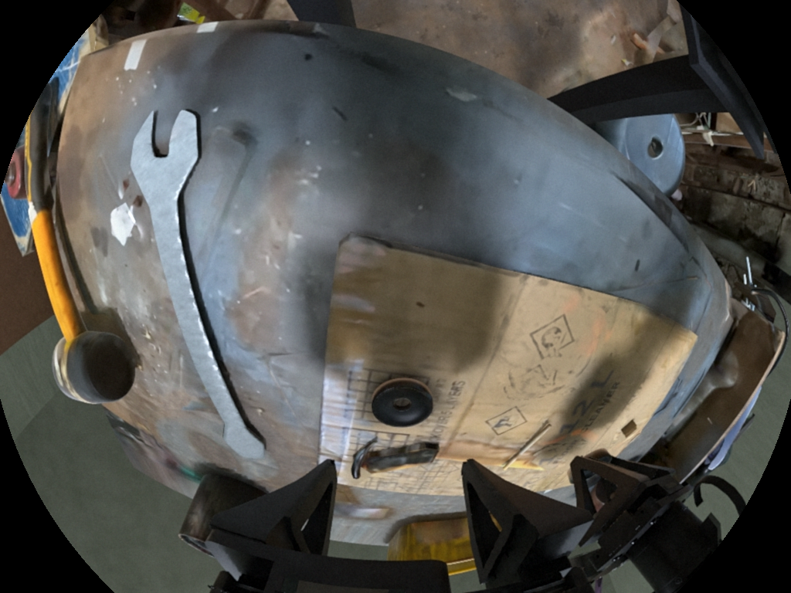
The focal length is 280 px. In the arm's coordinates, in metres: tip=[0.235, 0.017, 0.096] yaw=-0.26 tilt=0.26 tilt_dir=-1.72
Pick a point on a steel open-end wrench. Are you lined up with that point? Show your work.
Steel open-end wrench: pixel (159, 191)
Where the gripper would land: (396, 397)
Gap right in the picture ≈ -0.140 m
Gap up in the picture ≈ 0.147 m
Picture right, in the arm's axes = (cos(yaw), sin(yaw)) = (cos(-0.26), sin(-0.26)) = (0.966, -0.257)
Picture up, in the arm's axes = (-sin(yaw), cos(yaw)) = (0.257, 0.966)
Move = gap right × picture right + gap up × picture up = -0.140 × (0.966, -0.257) + 0.147 × (0.257, 0.966) = (-0.097, 0.178) m
Goal = tip + move = (0.235, 0.017) + (-0.097, 0.178) = (0.138, 0.195) m
Distance to move = √((-0.097)² + 0.178²) = 0.203 m
Lined up (within 0.02 m)? 0.203 ≥ 0.02, so no
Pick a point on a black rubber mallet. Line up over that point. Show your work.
Black rubber mallet: pixel (103, 360)
Where the gripper would land: (396, 397)
Gap right in the picture ≈ -0.233 m
Gap up in the picture ≈ 0.036 m
Picture right, in the arm's axes = (cos(yaw), sin(yaw)) = (cos(-0.26), sin(-0.26)) = (0.966, -0.257)
Picture up, in the arm's axes = (-sin(yaw), cos(yaw)) = (0.257, 0.966)
Move = gap right × picture right + gap up × picture up = -0.233 × (0.966, -0.257) + 0.036 × (0.257, 0.966) = (-0.216, 0.095) m
Goal = tip + move = (0.235, 0.017) + (-0.216, 0.095) = (0.019, 0.112) m
Distance to move = √((-0.216)² + 0.095²) = 0.236 m
Already lined up (within 0.02 m)? 0.236 ≥ 0.02, so no
